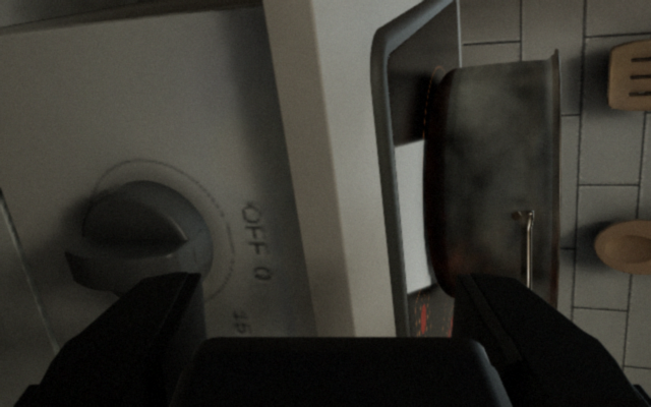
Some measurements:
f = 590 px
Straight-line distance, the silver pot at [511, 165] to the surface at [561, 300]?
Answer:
0.255 metres.
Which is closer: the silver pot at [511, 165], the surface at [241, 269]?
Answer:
The surface at [241, 269].
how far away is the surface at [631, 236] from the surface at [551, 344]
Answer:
0.336 metres.
